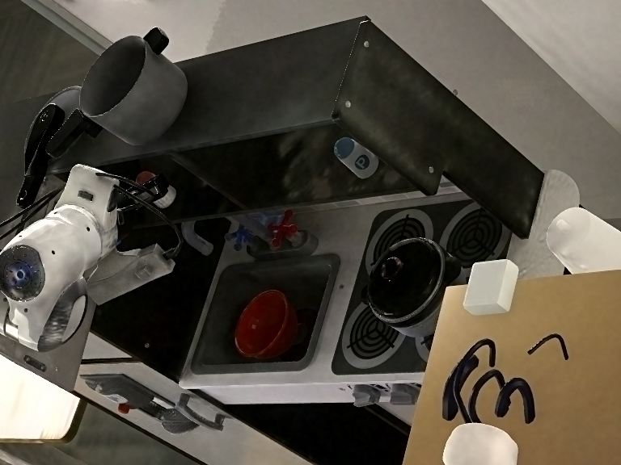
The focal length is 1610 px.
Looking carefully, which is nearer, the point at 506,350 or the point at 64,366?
the point at 506,350

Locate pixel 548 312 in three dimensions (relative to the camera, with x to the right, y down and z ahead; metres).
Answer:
(0.197, 0.067, 1.332)

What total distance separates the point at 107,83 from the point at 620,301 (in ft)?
3.320

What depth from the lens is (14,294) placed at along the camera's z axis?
1.973 meters

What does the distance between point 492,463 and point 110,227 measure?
3.031ft

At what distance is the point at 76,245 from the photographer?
200.9 cm

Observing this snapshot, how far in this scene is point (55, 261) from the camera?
6.466ft

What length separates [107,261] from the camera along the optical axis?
2.122m

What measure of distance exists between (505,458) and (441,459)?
8.3 centimetres

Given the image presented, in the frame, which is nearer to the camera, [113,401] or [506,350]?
[506,350]

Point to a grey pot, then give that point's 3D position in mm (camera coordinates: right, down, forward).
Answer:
[134,68], at (-232, -217, 2125)

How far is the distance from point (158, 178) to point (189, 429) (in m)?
0.558

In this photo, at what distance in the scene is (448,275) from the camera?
205.6 cm

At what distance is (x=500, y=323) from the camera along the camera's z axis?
1.363 meters

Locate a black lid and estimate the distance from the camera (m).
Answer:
(419,273), 2.064 m

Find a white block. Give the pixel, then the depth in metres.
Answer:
(490, 280), 1.368 metres

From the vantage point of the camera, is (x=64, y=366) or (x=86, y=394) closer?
(x=64, y=366)

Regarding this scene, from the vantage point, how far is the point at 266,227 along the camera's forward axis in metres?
2.361

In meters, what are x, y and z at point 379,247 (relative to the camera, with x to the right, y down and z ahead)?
(0.097, 0.021, 2.259)

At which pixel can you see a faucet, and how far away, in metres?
(192,236), 2.321 metres

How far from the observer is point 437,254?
2075 millimetres
